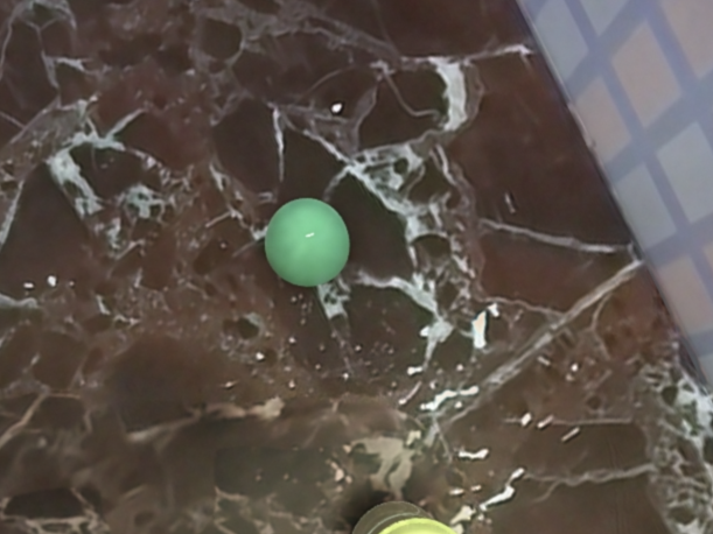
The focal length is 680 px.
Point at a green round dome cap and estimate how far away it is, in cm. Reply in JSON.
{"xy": [320, 239], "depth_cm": 45.2}
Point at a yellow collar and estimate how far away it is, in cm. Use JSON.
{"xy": [423, 531], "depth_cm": 35.9}
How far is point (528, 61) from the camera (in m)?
0.563
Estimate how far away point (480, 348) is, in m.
0.513
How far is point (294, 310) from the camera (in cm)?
49.3
